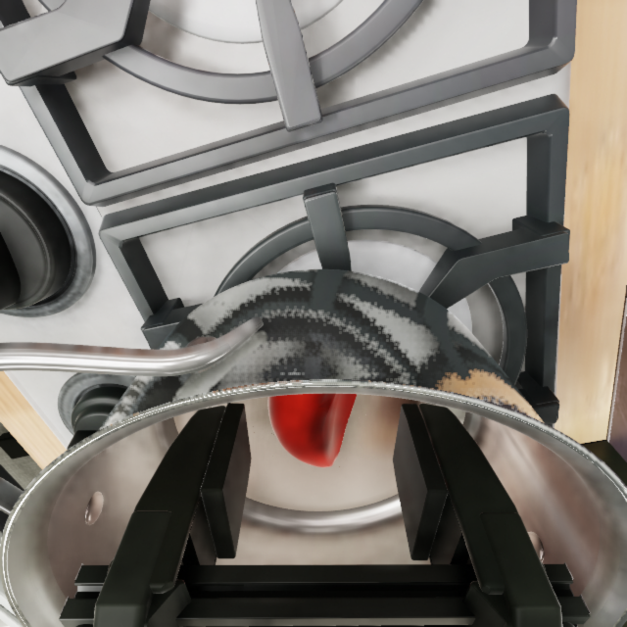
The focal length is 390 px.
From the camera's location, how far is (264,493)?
0.155 meters

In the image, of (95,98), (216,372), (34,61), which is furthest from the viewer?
(95,98)

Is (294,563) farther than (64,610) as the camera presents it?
Yes

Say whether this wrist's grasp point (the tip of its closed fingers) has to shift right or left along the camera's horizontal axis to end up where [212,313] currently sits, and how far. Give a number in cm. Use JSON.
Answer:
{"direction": "left", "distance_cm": 2.7}

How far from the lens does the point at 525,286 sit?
137 mm

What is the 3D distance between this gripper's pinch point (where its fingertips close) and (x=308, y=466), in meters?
0.040

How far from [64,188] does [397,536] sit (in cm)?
16.6

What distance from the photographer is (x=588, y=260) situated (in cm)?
14.6

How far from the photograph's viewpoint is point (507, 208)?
0.124 m

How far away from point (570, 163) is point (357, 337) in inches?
4.35

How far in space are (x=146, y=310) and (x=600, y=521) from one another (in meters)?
0.130

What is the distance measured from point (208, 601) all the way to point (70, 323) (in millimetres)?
110

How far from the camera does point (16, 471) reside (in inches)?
42.74

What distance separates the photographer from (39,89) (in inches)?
3.90

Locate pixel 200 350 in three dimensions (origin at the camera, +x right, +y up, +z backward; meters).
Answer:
(-0.019, -0.006, -0.067)

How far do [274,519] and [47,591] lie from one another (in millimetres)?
88

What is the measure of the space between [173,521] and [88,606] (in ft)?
0.070

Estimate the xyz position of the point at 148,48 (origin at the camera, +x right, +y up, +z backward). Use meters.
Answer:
(-0.044, 0.070, -0.104)

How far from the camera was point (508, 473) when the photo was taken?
120 millimetres

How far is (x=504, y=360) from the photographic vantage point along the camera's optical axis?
0.137m

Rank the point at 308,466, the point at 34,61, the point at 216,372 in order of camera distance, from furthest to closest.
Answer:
the point at 308,466 → the point at 34,61 → the point at 216,372

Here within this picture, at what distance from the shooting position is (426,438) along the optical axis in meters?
0.096

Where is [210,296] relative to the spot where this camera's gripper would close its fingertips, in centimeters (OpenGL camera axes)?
(-3.9, 4.3, -2.5)

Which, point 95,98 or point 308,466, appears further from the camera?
point 308,466

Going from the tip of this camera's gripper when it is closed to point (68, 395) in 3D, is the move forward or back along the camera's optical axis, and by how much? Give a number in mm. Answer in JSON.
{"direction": "forward", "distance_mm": 44}

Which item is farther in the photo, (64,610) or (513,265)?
(513,265)

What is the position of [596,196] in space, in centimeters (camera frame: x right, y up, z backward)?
(9.7, 4.0, -13.4)
